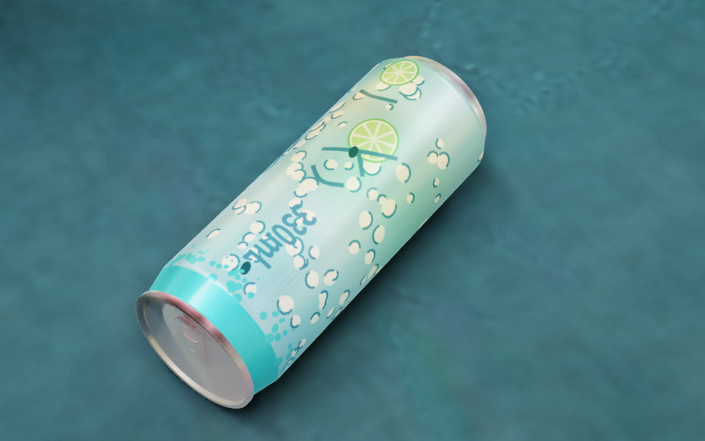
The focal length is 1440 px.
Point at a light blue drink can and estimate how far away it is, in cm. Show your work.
Location: (394, 139)
Endpoints: (172, 371), (462, 80)
Size in pixels = sqrt((462 - 172)^2 + (371 - 80)^2) = 411 px
Physical size ≈ 15.4 cm
Distance = focal length * physical size / size in pixels = 1440 * 15.4 / 411 = 54.0 cm
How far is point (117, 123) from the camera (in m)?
0.609
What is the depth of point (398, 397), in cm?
52.8
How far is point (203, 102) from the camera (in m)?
0.617
